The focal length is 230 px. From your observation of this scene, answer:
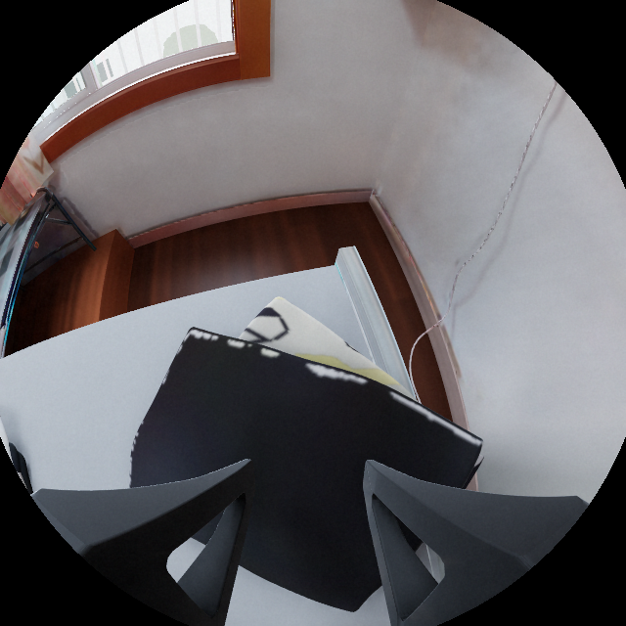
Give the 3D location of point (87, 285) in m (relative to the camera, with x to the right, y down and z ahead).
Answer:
(-1.054, -0.130, 0.713)

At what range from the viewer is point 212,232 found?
3.568ft

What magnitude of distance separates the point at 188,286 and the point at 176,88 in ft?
2.77

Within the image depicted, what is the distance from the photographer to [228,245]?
106.4 centimetres

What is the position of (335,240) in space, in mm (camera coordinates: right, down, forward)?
(115, -364, 1115)

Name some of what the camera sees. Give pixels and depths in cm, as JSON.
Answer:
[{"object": "window", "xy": [244, 66], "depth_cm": 41.2}]

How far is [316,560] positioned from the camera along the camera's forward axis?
0.248 feet

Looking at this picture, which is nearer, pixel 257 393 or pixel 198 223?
pixel 257 393

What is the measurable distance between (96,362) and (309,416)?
219 mm

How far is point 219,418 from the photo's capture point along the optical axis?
107mm

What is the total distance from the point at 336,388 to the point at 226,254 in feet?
3.54

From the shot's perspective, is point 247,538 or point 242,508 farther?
point 247,538

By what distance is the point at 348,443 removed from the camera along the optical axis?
0.10m

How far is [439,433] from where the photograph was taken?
9.5 centimetres

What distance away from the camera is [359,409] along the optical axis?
0.10m

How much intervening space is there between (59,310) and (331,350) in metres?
1.38

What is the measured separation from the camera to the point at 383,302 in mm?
1013
